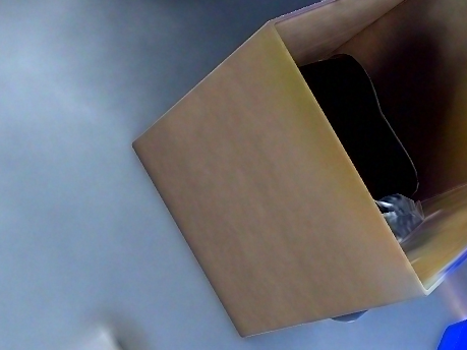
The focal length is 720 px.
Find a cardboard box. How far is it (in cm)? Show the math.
Position in the image: (329, 258)
Opposite edges: (285, 14), (437, 285)
Size in the image = √((437 − 285)² + (285 − 14)²) = 311 px
Real size ≈ 33.3 cm
Distance from the camera = focal length × real size / size in the image = 720 × 33.3 / 311 = 77.1 cm
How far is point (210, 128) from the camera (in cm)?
86.8
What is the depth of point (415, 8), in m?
1.118
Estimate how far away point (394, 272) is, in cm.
74.5
